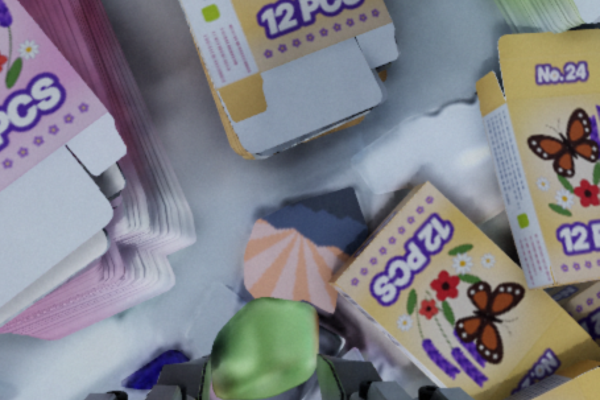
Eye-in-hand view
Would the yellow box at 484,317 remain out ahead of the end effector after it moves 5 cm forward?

yes

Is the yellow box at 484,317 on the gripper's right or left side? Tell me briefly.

Right, no doubt.

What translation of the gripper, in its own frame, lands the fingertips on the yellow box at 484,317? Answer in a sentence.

Go 10.7 cm to the right, 1.0 cm down and 10.1 cm forward.

